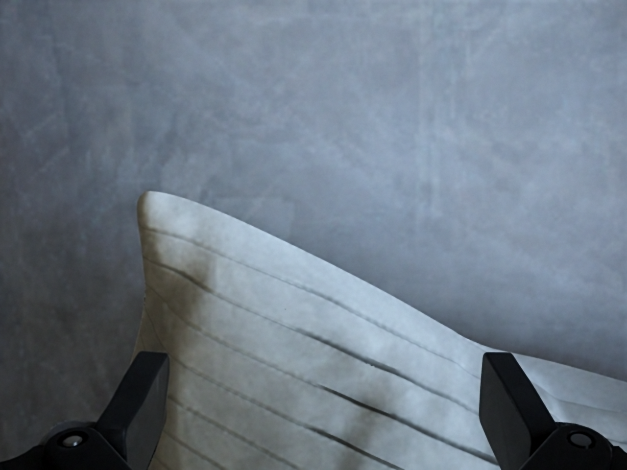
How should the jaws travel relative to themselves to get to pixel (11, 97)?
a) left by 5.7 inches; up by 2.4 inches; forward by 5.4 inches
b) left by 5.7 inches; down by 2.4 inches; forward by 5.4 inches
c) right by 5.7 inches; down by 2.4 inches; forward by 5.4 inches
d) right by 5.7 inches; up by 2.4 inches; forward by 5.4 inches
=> a
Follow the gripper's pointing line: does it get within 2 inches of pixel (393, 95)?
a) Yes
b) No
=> b
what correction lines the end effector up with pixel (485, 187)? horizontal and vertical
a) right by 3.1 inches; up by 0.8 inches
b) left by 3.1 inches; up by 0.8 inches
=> a
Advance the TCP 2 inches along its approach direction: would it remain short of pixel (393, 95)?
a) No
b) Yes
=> b
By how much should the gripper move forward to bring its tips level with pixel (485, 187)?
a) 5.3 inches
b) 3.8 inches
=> a
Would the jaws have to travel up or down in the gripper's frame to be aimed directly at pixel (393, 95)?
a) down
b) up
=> b
